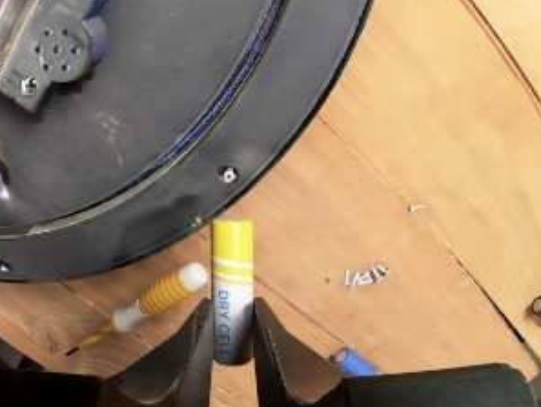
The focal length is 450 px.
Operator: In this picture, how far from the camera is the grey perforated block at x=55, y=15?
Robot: 5.8 inches
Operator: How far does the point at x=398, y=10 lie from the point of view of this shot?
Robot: 7.6 inches
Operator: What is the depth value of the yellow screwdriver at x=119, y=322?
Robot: 10.4 inches
